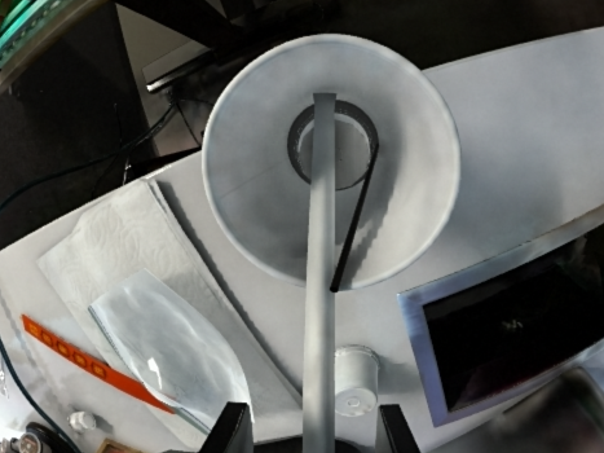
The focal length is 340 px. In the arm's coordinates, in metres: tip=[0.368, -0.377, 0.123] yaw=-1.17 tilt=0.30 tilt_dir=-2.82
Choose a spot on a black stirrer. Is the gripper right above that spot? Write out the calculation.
Black stirrer: at (362, 196)
Going straight down, the gripper lands at: (324, 249)
Gap right in the image ≈ 0.020 m
Gap up in the image ≈ 0.058 m
Image right, in the arm's axes = (cos(yaw), sin(yaw)) = (cos(-1.17), sin(-1.17)) = (0.390, -0.921)
Image up, in the arm's axes = (-sin(yaw), cos(yaw)) = (0.921, 0.390)
Move = gap right * image right + gap up * image up = 0.020 * (0.390, -0.921) + 0.058 * (0.921, 0.390) = (0.061, 0.004) m
New position = tip + move = (0.368, -0.377) + (0.061, 0.004) = (0.429, -0.373) m
Distance to move = sqrt(0.061^2 + 0.004^2) = 0.061 m
Lined up (within 0.02 m)? 0.061 >= 0.02, so no
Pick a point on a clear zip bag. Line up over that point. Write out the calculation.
Clear zip bag: at (142, 317)
Going straight down, the gripper lands at: (324, 249)
Gap right in the image ≈ -0.155 m
Gap up in the image ≈ -0.063 m
Image right, in the arm's axes = (cos(yaw), sin(yaw)) = (cos(-1.17), sin(-1.17)) = (0.390, -0.921)
Image up, in the arm's axes = (-sin(yaw), cos(yaw)) = (0.921, 0.390)
Move = gap right * image right + gap up * image up = -0.155 * (0.390, -0.921) + (-0.063) * (0.921, 0.390) = (-0.118, 0.118) m
New position = tip + move = (0.368, -0.377) + (-0.118, 0.118) = (0.250, -0.259) m
Distance to move = sqrt((-0.118)^2 + 0.118^2) = 0.167 m
Lined up to begin with (within 0.02 m)? 0.167 >= 0.02, so no
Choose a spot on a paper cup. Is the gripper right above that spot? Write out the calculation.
Paper cup: at (378, 80)
Going straight down, the gripper lands at: (324, 249)
Gap right in the image ≈ 0.025 m
Gap up in the image ≈ 0.110 m
Image right, in the arm's axes = (cos(yaw), sin(yaw)) = (cos(-1.17), sin(-1.17)) = (0.390, -0.921)
Image up, in the arm's axes = (-sin(yaw), cos(yaw)) = (0.921, 0.390)
Move = gap right * image right + gap up * image up = 0.025 * (0.390, -0.921) + 0.110 * (0.921, 0.390) = (0.111, 0.020) m
New position = tip + move = (0.368, -0.377) + (0.111, 0.020) = (0.479, -0.357) m
Distance to move = sqrt(0.111^2 + 0.020^2) = 0.113 m
Lined up (within 0.02 m)? 0.113 >= 0.02, so no
